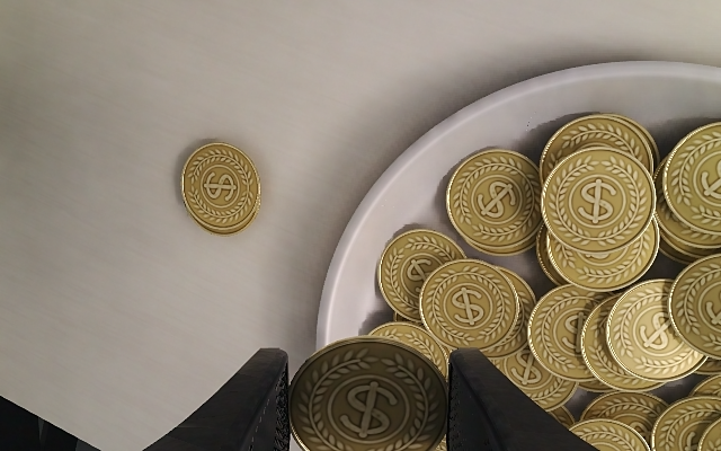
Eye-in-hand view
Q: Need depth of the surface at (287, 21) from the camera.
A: 8.4 inches
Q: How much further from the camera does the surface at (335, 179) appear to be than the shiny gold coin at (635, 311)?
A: 1.2 inches
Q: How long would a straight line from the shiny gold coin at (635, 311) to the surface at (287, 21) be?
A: 6.2 inches
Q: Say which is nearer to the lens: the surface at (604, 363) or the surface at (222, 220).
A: The surface at (604, 363)
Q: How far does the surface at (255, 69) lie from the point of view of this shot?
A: 8.7 inches
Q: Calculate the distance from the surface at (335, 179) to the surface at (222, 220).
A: 1.9 inches
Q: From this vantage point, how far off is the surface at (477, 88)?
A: 7.9 inches
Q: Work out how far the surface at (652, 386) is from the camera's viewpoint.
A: 7.6 inches
